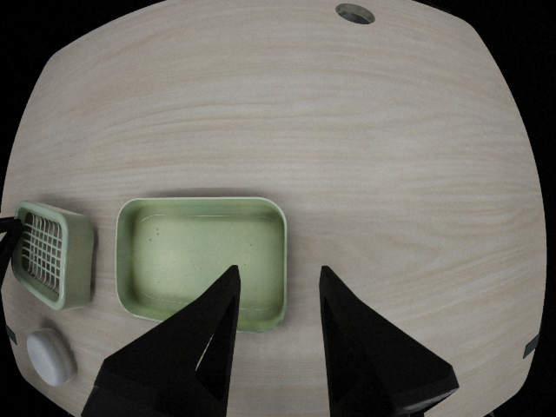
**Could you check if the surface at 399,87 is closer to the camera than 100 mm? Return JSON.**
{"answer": false}

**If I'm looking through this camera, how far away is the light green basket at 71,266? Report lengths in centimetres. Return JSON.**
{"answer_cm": 12.8}

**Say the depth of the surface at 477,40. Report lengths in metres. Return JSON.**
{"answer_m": 0.198}

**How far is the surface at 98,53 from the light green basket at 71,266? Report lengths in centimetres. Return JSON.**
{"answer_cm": 29.1}

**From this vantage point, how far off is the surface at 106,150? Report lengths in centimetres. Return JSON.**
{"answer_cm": 17.5}

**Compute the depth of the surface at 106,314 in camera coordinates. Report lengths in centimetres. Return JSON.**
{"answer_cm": 15.1}

